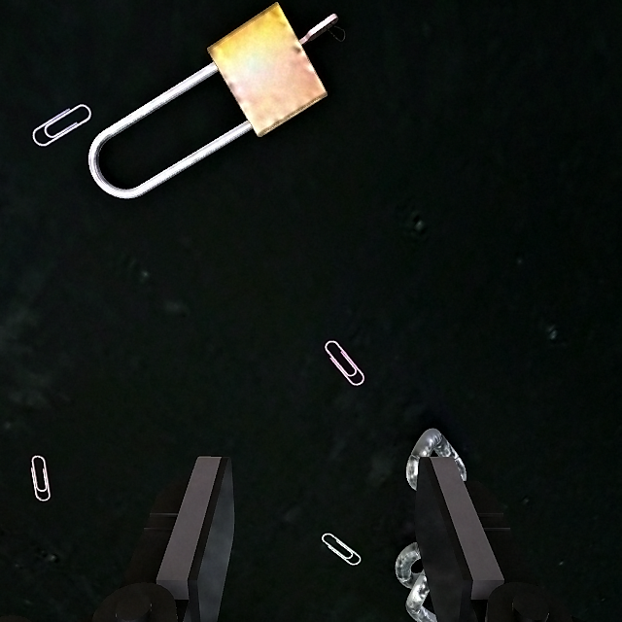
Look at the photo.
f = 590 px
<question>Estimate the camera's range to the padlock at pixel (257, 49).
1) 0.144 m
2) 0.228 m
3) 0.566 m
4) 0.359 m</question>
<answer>2)</answer>
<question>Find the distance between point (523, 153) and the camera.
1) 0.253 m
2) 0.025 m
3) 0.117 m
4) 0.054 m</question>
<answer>1)</answer>
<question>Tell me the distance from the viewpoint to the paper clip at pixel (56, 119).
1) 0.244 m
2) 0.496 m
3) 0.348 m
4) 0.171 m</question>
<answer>1)</answer>
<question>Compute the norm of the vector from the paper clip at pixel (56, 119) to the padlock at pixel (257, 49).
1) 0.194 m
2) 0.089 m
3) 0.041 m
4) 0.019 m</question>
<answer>2)</answer>
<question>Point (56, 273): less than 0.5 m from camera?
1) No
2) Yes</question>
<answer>2)</answer>
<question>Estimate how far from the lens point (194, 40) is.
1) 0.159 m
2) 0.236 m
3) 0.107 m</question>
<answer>2)</answer>
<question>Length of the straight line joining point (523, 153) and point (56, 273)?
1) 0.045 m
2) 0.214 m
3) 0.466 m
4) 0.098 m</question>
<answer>2)</answer>
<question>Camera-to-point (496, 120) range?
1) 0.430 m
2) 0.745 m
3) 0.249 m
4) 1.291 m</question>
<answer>3)</answer>
